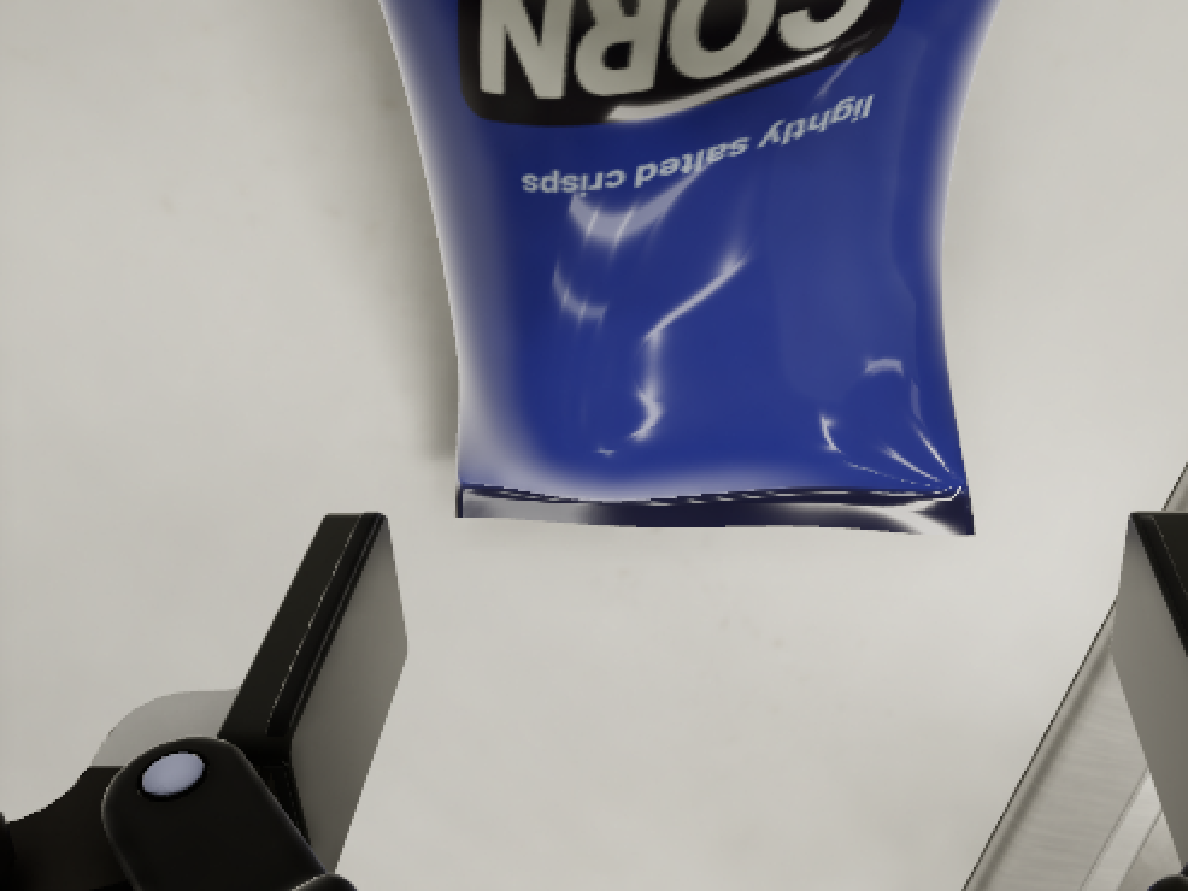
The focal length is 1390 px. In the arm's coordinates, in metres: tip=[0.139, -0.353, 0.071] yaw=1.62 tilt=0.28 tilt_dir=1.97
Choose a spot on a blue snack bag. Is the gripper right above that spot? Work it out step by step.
Blue snack bag: at (743, 222)
Where the gripper would land: (671, 349)
Error right in the picture ≈ 0.010 m
Error up in the picture ≈ 0.025 m
Picture right, in the arm's axes = (cos(yaw), sin(yaw)) = (cos(1.62), sin(1.62)) = (-0.049, 0.999)
Picture up, in the arm's axes = (-sin(yaw), cos(yaw)) = (-0.999, -0.049)
Move = error right * picture right + error up * picture up = 0.010 * (-0.049, 0.999) + 0.025 * (-0.999, -0.049) = (-0.025, 0.009) m
Goal = tip + move = (0.139, -0.353) + (-0.025, 0.009) = (0.114, -0.344) m
Distance to move = sqrt((-0.025)^2 + 0.009^2) = 0.027 m
Lined up (within 0.02 m)? 0.027 >= 0.02, so no
